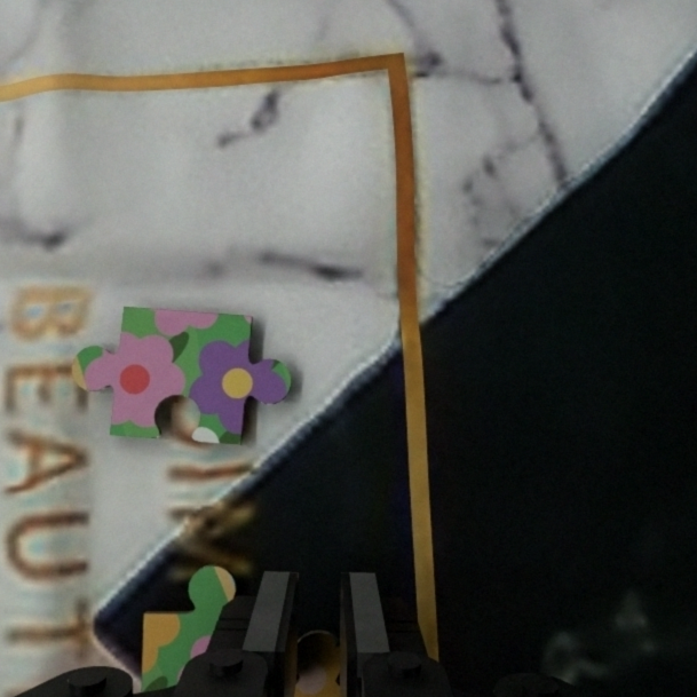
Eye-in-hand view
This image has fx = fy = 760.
Does the spot at pixel (387, 219) sit beyond the 30cm mark from the camera? no
What depth does the camera see the spot at pixel (2, 554) at? Round it. 17cm
Is the spot at pixel (227, 81) out past 8cm from the camera? yes
Is the spot at pixel (394, 428) at less than 7cm from the camera? no
Roughly how far is the spot at pixel (227, 81) from the spot at pixel (387, 219) in the actual scene? Round it. 5cm
